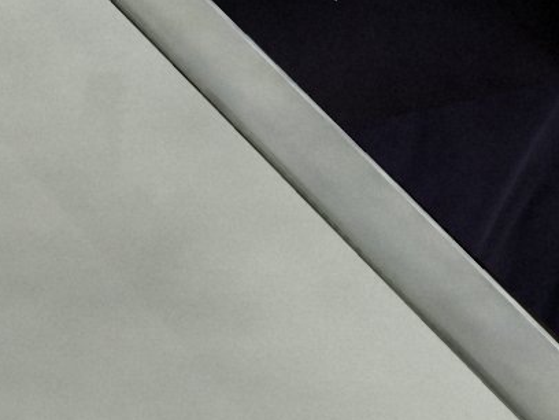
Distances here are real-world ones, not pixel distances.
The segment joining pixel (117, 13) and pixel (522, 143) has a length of 11.4 inches.
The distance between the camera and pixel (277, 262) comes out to 21.9 inches.
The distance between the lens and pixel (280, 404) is 20.7 inches.
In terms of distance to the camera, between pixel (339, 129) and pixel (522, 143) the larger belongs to pixel (522, 143).
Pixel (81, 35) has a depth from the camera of 23.6 inches.
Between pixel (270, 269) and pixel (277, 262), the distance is 0.1 inches.
